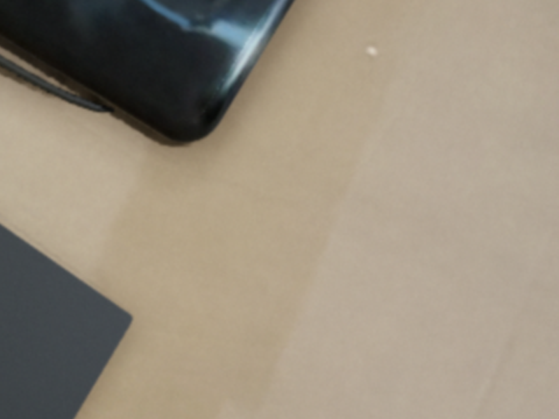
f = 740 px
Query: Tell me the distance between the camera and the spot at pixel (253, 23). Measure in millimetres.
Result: 193
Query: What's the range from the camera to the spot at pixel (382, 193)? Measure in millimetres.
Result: 207
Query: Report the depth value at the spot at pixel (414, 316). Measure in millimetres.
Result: 206
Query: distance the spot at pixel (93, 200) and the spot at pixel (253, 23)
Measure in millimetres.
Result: 61
